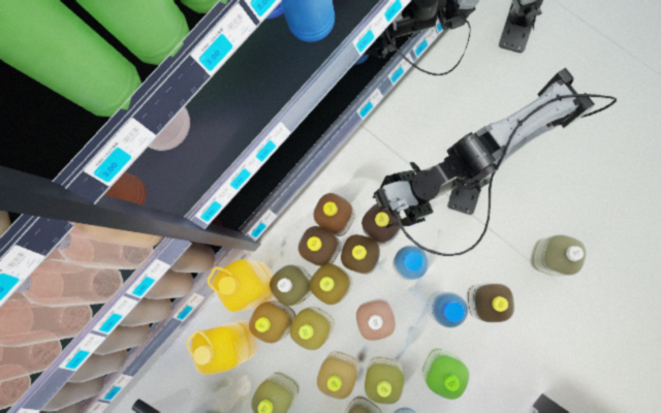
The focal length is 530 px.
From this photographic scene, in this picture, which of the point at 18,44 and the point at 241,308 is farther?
the point at 241,308

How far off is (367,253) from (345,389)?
0.312 m

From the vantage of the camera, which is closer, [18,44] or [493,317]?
[18,44]

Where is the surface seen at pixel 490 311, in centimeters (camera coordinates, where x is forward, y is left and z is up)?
(119.4, -35.9, -23.6)

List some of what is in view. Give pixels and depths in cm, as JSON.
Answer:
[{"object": "yellow bottle", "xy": [234, 341], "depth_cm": 119.6}]

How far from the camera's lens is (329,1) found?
900 millimetres

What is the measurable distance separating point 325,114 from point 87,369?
2.629 ft

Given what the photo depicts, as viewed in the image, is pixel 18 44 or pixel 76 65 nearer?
pixel 18 44

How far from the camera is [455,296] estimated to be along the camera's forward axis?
117.6 cm

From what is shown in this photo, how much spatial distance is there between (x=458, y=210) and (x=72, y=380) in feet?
3.199

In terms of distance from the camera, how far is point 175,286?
1.194 m

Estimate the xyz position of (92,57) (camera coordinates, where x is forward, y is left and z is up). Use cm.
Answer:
(49.7, 22.3, 14.0)

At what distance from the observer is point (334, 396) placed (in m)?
1.216

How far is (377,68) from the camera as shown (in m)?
1.355

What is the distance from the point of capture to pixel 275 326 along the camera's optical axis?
123.5 cm

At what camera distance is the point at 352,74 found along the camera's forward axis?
1359 millimetres

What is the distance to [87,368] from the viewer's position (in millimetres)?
1130

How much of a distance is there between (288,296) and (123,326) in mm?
374
